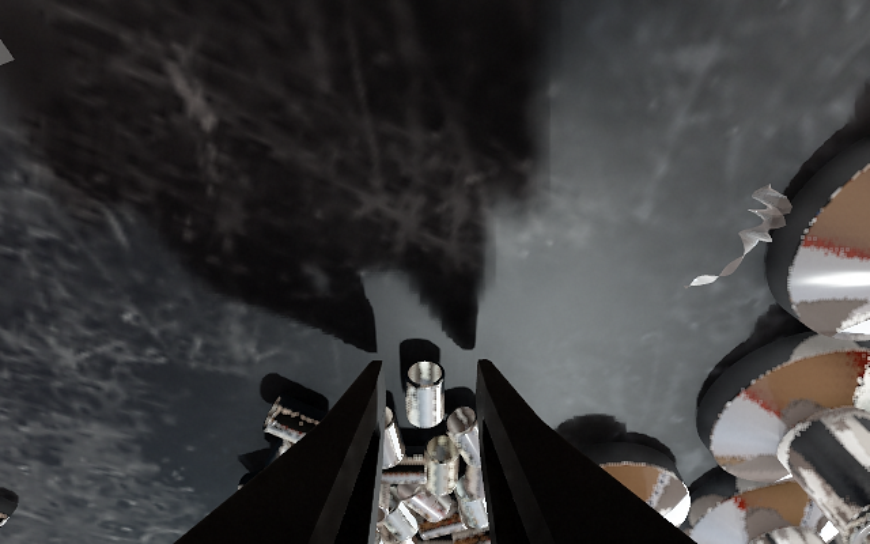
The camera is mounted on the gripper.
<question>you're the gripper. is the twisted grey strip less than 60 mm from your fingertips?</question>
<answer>nope</answer>
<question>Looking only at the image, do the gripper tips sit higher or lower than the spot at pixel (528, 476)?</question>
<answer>higher</answer>
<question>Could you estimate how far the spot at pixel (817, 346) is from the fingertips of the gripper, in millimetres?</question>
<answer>roughly 105 mm</answer>
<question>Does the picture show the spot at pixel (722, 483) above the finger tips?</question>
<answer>nope</answer>
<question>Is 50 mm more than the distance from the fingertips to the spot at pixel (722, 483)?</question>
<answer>nope</answer>
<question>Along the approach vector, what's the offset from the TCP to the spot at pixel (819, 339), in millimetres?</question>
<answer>roughly 7 mm</answer>
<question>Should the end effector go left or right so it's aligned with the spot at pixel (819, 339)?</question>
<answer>right</answer>
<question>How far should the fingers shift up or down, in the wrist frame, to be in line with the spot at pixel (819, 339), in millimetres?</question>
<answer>up 6 mm</answer>
